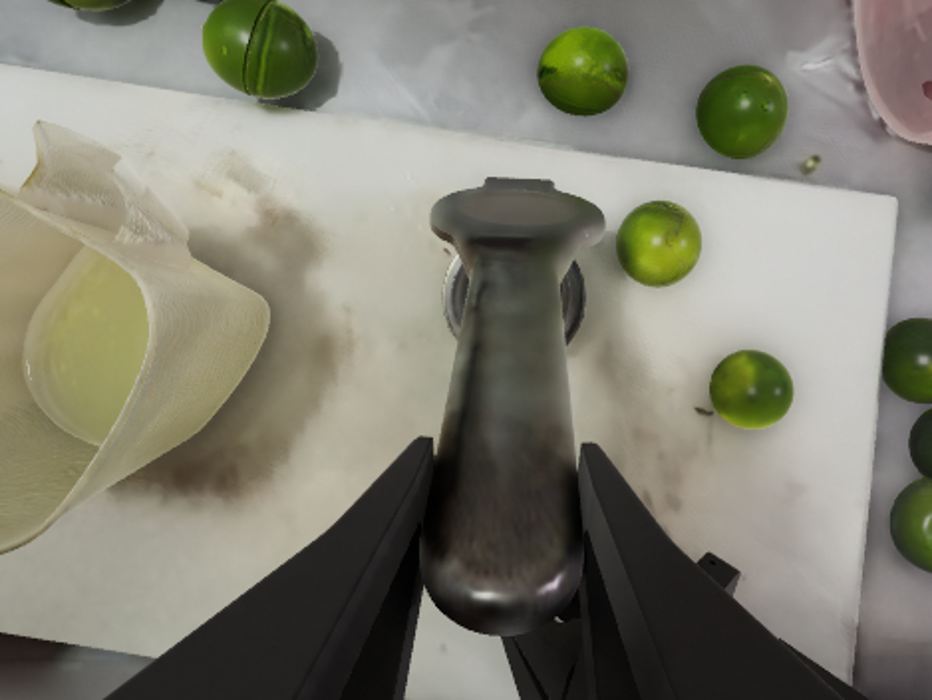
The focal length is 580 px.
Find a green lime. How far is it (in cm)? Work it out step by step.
Location: (646, 255)
Endpoints: (658, 201), (658, 288)
Size in the image = 288 - 201 = 87 px
Physical size ~ 4.4 cm
Distance = focal length * physical size / size in the image = 580 * 4.4 / 87 = 29.3 cm
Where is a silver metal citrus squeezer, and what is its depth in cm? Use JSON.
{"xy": [497, 444], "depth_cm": 10.8}
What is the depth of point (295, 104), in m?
0.323
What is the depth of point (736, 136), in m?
0.305
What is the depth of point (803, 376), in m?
0.301
